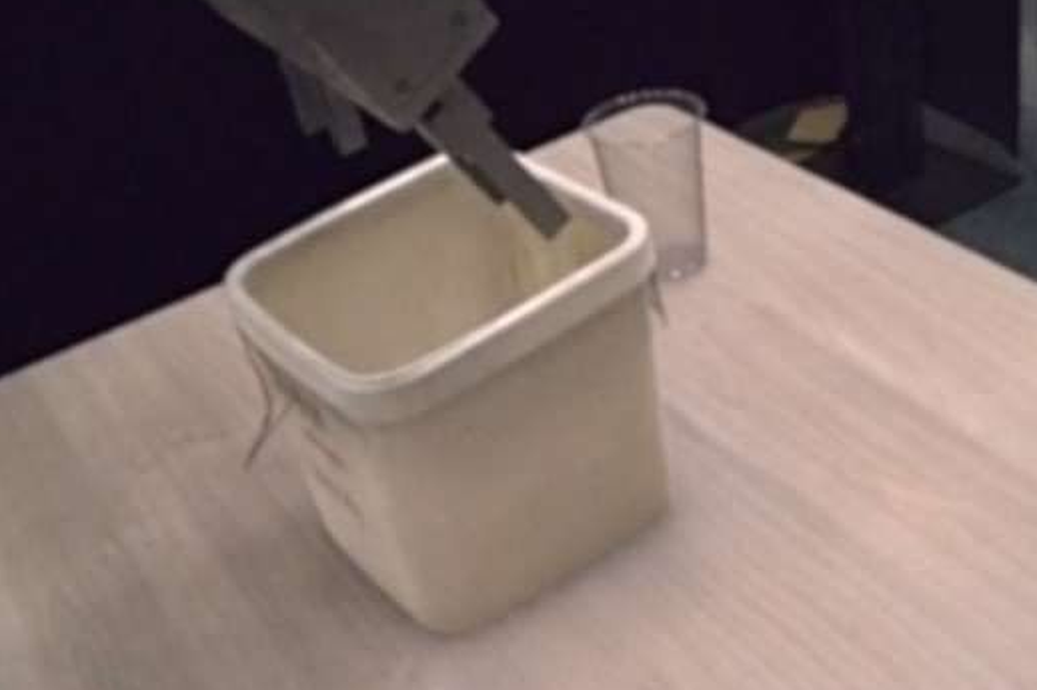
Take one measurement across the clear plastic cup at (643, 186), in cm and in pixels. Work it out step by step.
True span ≈ 5.7 cm
Edge pixels: (604, 187), (702, 186)
Apparent span = sqrt((702 - 604)^2 + (187 - 186)^2) = 98 px
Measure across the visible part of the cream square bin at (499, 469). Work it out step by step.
True span ≈ 17.3 cm
Edge pixels: (308, 483), (664, 435)
Apparent span = sqrt((664 - 308)^2 + (483 - 435)^2) = 359 px
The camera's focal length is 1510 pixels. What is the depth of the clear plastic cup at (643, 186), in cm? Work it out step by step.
Depth = focal length * true span / apparent span = 1510 * 5.7 / 98 = 87.8 cm
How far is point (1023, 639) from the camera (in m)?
0.624
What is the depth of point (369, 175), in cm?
199.6
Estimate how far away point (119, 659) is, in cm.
72.6
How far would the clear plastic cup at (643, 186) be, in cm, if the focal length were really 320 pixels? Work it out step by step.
Depth = focal length * true span / apparent span = 320 * 5.7 / 98 = 18.6 cm
